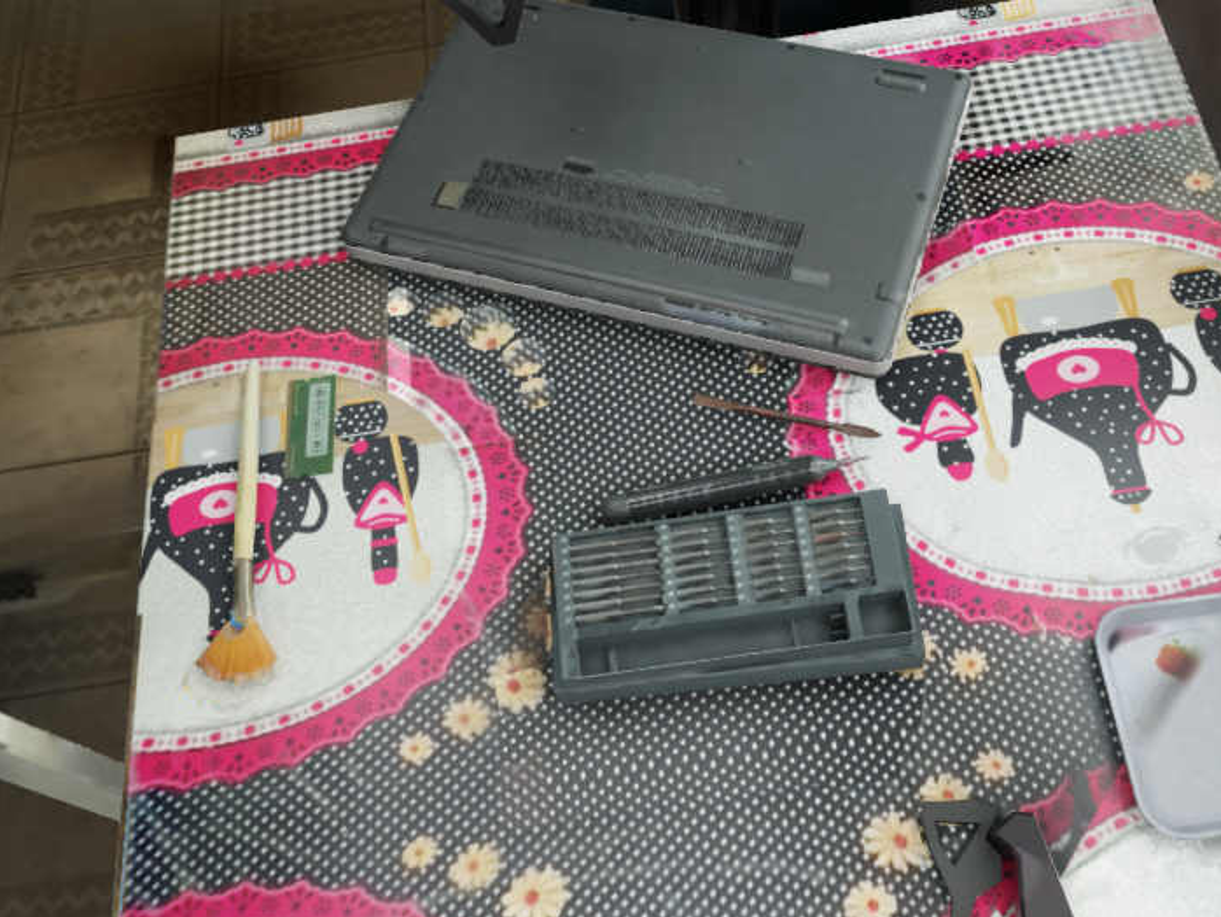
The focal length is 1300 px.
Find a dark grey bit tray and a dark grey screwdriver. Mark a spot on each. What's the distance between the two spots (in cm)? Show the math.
Dark grey bit tray: at (733, 613), depth ≈ 66.6 cm
Dark grey screwdriver: at (803, 469), depth ≈ 73.2 cm
Offset in the image plane ≈ 8.6 cm
Depth offset = 73.2 − 66.6 = 6.6 cm
Straight-line distance = √(offset in the image plane² + depth offset²) = √(8.6² + 6.6²) = 10.8 cm
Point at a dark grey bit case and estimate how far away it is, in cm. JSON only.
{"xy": [726, 679], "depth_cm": 68.2}
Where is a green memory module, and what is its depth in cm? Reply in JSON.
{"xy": [312, 408], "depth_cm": 79.8}
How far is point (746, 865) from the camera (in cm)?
65.4
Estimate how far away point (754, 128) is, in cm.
83.7
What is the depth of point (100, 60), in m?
2.02
